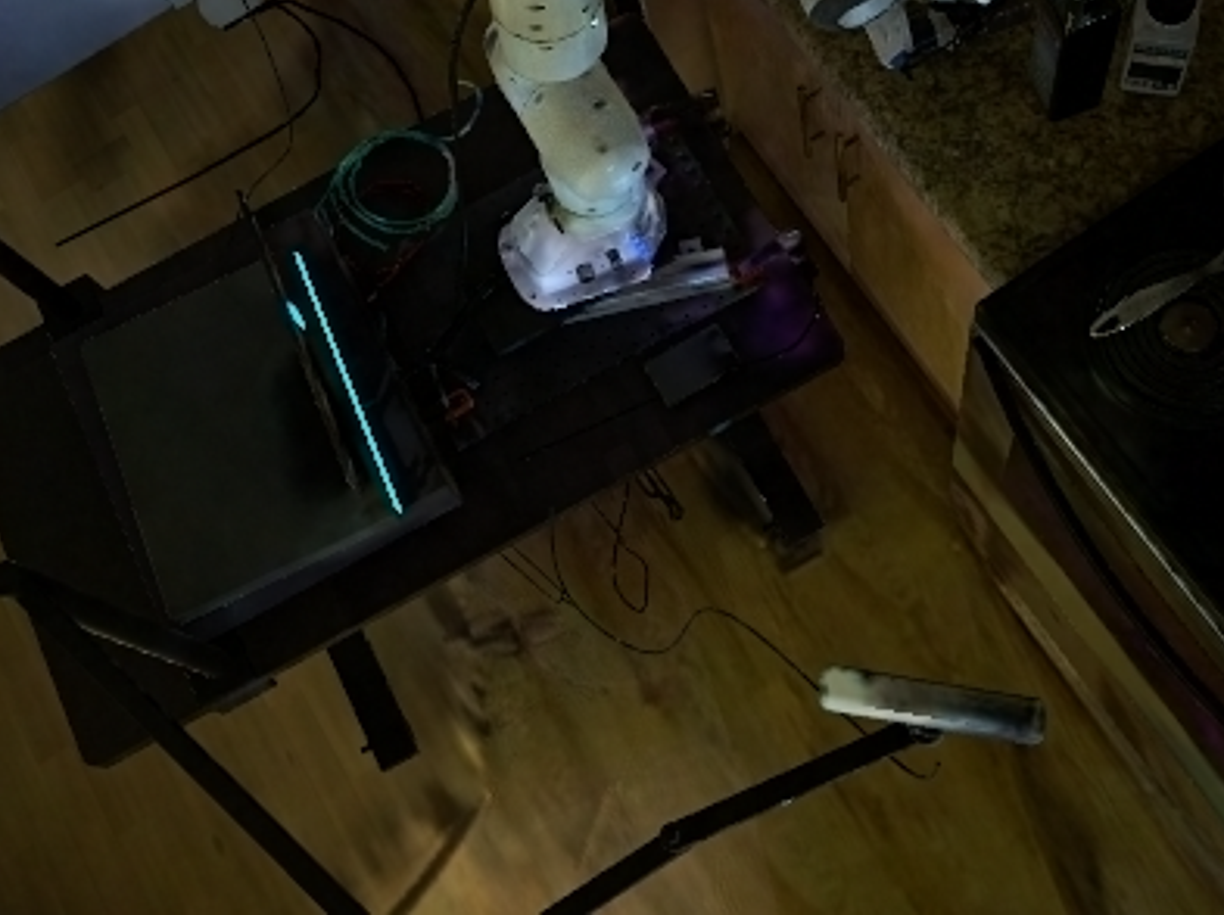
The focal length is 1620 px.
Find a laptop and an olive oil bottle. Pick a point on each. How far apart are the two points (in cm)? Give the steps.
Laptop: pixel (238, 434), depth: about 200.6 cm
Olive oil bottle: pixel (1085, 54), depth: about 186.0 cm
Difference across the image: about 110.6 cm
Depth difference = 200.6 - 186.0 = 14.6 cm
Straight-line distance = sqrt(difference across the image^2 + depth difference^2) = sqrt(110.6^2 + 14.6^2) = 111.6 cm
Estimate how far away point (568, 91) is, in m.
1.722
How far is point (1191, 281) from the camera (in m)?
1.786
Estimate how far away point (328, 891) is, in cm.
142.3
